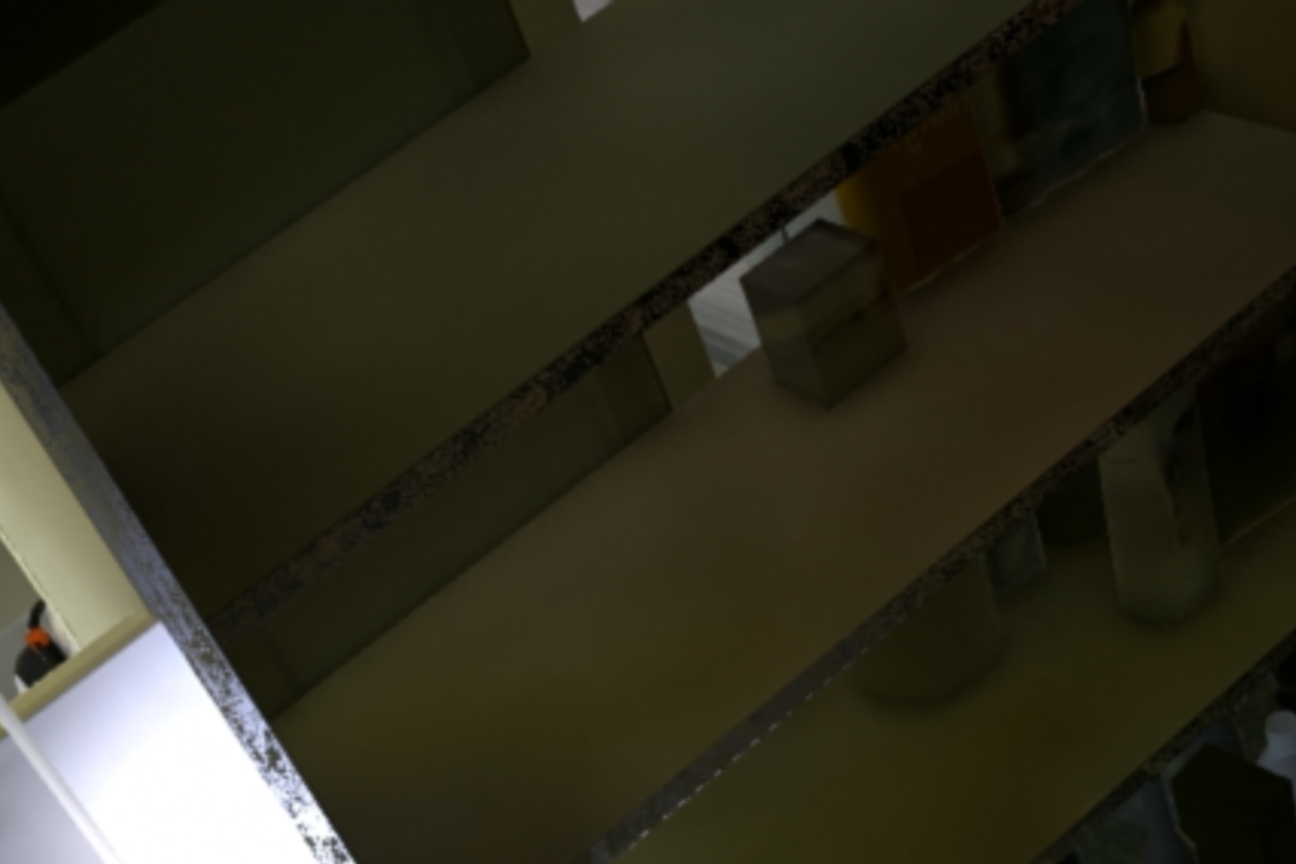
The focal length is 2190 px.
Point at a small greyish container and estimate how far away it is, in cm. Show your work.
Pixel: (847, 317)
Edge pixels: (797, 231), (853, 391)
Size in the image = √((853 - 797)² + (391 - 231)²) = 170 px
True size ≈ 11.6 cm
Depth = focal length × true size / size in the image = 2190 × 11.6 / 170 = 149.4 cm
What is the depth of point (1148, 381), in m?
1.42
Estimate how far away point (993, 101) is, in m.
1.53
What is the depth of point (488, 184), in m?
1.30
